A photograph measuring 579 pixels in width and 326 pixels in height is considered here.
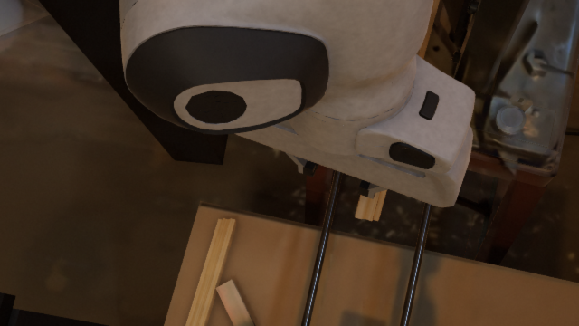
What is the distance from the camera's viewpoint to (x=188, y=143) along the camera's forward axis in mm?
1501

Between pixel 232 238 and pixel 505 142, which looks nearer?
pixel 505 142

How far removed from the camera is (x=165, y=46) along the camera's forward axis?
0.292 meters

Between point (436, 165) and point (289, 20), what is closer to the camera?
point (289, 20)

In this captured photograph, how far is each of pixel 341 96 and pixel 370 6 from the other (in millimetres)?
77

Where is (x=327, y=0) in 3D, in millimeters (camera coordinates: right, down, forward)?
(18, -78, 285)

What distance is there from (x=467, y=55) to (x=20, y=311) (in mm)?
598

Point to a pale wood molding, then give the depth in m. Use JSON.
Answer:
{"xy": [223, 226], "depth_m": 0.722}

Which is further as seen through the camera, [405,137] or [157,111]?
[405,137]

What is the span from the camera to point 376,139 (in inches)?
15.18

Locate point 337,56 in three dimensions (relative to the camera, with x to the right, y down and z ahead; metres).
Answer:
(0.026, -0.057, 0.317)

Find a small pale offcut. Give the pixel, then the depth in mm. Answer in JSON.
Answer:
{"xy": [228, 301], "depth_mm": 688}

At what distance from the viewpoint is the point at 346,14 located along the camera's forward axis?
0.291 metres

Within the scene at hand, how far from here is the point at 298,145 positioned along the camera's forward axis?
1.567ft

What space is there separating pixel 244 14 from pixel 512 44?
0.390 meters

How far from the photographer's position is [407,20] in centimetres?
30.4

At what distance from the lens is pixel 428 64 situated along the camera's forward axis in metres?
0.408

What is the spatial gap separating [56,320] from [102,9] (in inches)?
18.82

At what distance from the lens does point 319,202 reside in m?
0.879
